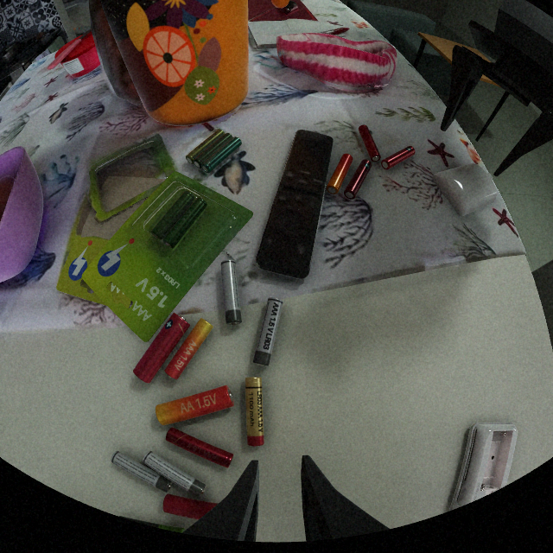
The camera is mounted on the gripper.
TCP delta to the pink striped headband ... Right by 70 millimeters, then up by 291 millimeters, then forward by 196 millimeters.
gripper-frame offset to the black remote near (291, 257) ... Right by 9 millimeters, then up by 84 millimeters, then forward by 98 millimeters.
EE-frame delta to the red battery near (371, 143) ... Right by 85 millimeters, then up by 186 millimeters, then forward by 155 millimeters.
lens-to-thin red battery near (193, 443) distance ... 147 millimeters.
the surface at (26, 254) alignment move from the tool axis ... Left by 214 millimeters, then up by 92 millimeters.
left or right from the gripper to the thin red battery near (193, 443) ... Left.
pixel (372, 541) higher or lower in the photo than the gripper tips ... Lower.
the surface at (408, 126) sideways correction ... Right by 143 millimeters.
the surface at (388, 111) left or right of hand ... Right.
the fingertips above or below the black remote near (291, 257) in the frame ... Below.
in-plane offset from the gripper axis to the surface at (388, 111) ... Right by 126 millimeters, then up by 245 millimeters.
